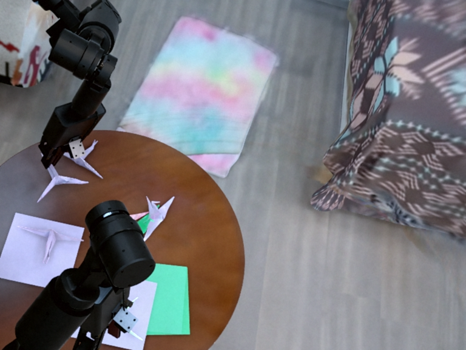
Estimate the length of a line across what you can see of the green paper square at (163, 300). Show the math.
Actual size: about 14.4 cm
Edges: (161, 332), (166, 265)
Apparent size = sqrt((166 - 161)^2 + (332 - 265)^2) = 67 px
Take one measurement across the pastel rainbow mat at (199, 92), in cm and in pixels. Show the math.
Actual size: about 40.0 cm
Edges: (149, 69), (253, 117)
Apparent size = sqrt((253 - 149)^2 + (117 - 69)^2) = 115 px
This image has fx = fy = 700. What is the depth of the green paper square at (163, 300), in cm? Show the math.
Distance from the camera = focal length * actual size / apparent size = 700 * 14.4 / 67 = 150.4 cm
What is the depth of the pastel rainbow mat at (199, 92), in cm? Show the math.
Distance from the camera = focal length * actual size / apparent size = 700 * 40.0 / 115 = 243.5 cm
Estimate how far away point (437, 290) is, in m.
2.28
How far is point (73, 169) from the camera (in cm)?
154.9
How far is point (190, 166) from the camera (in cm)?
161.8
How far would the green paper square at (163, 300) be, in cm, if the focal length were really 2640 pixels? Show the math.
Distance from the camera = focal length * actual size / apparent size = 2640 * 14.4 / 67 = 567.4 cm
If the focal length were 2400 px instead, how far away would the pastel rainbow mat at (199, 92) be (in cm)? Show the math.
Distance from the camera = focal length * actual size / apparent size = 2400 * 40.0 / 115 = 834.8 cm
